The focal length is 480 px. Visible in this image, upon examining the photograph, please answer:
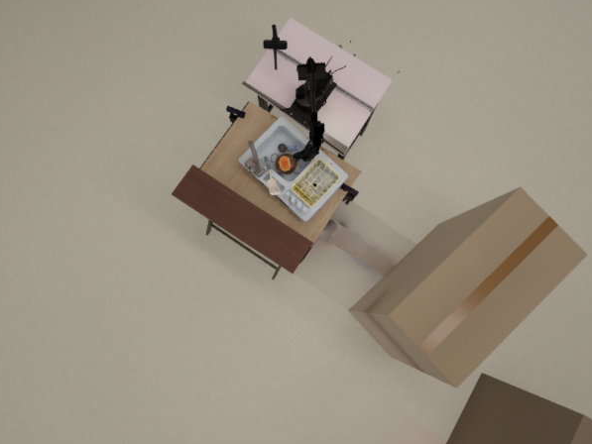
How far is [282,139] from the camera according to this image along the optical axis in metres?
2.068

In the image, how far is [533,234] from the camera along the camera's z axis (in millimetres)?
1800

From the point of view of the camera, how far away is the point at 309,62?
1.747m

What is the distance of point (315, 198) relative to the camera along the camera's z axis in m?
2.024

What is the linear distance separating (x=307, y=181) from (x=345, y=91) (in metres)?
0.471

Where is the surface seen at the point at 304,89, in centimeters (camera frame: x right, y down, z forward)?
(3.8, -56.7, 204.2)

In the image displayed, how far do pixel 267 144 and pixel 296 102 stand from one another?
9.30 inches

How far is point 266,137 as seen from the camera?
2.004 m

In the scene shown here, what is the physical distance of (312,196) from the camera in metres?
2.025

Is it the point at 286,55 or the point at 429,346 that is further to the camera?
the point at 286,55

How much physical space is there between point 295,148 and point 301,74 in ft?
1.292

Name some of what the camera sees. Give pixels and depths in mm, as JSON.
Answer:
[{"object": "yellow basket", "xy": [298, 195], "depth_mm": 1966}, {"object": "blue sink", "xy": [277, 135], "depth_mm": 2069}]

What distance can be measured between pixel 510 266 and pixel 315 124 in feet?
2.975

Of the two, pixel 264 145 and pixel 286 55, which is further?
pixel 286 55

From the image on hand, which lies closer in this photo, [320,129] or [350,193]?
[320,129]

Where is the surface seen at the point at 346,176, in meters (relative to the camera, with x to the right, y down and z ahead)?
(0.211, -0.188, 1.985)

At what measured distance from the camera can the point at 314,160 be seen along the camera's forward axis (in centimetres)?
199.4

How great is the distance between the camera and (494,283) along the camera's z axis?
1.769 metres
